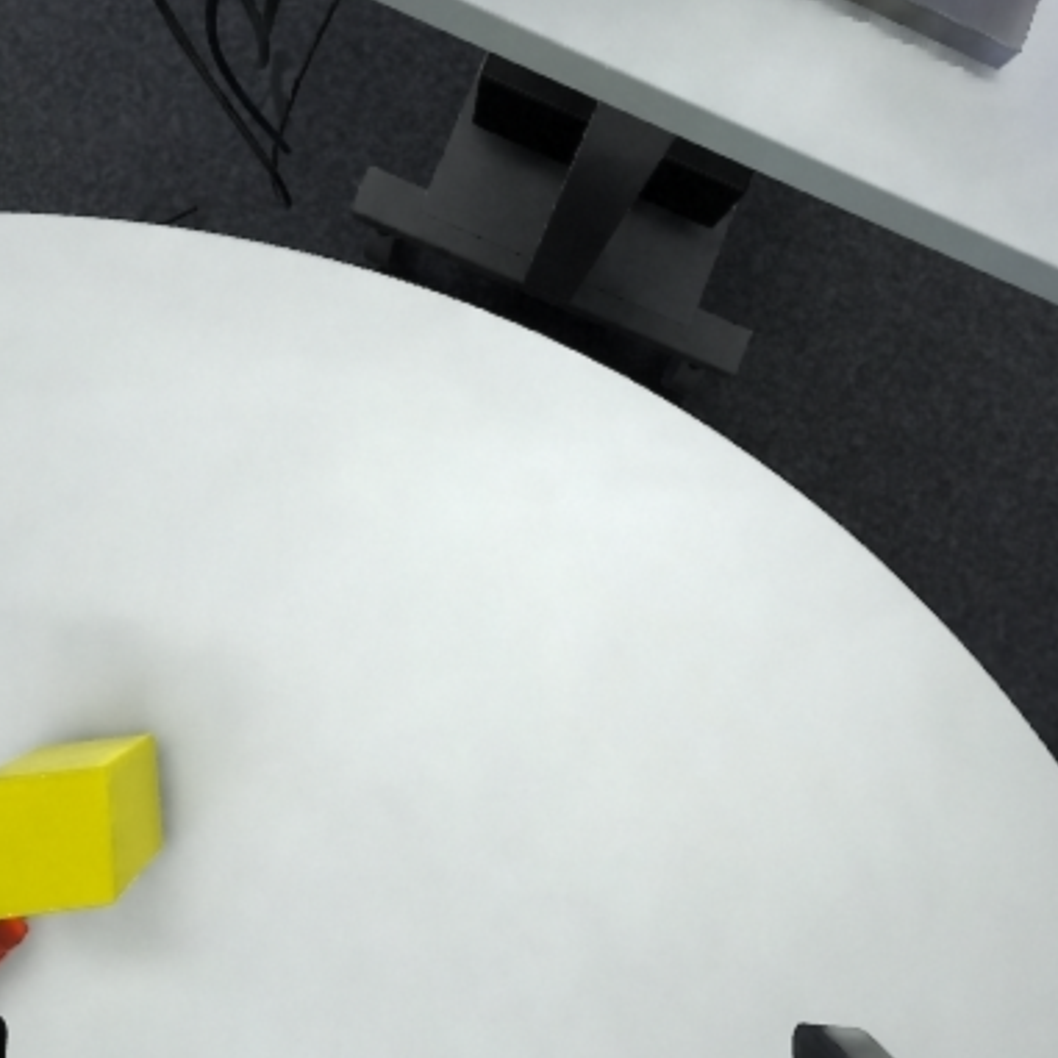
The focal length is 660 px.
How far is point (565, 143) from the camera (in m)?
0.859
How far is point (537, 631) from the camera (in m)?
0.304
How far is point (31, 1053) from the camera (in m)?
0.279
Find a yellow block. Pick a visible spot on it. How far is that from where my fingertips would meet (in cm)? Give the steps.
Where the fingertips would meet: at (403, 1027), depth ≈ 8.4 cm
Yellow block: at (26, 848), depth ≈ 23.7 cm
Forward = object depth − fingertip depth = 23.7 − 8.4 = 15.3 cm
Right of the fingertips ≈ -14.6 cm
Down from the fingertips ≈ 5.1 cm
Distance = √(forward² + right² + down²) = √(15.3² + (-14.6)² + 5.1²) = 21.8 cm
